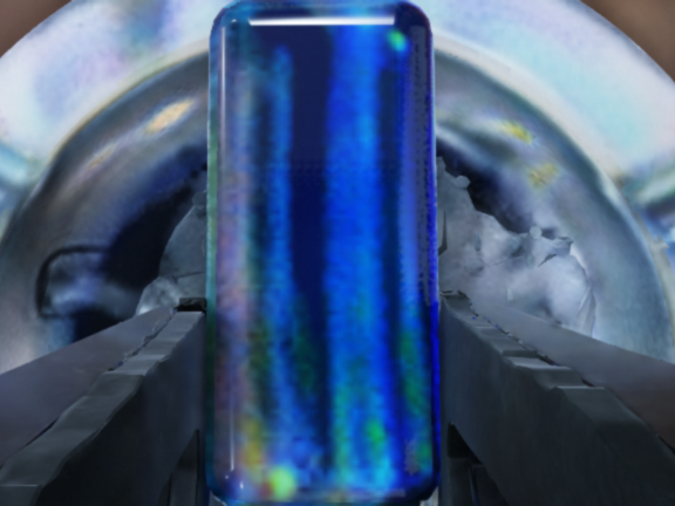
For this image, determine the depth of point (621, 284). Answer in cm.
14.3 centimeters
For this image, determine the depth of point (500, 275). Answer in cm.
14.5 centimeters
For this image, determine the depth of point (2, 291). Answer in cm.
13.7 centimeters
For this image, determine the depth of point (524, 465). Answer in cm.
6.2 centimeters
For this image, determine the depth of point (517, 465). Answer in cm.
6.4 centimeters
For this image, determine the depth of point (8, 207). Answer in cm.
13.6 centimeters
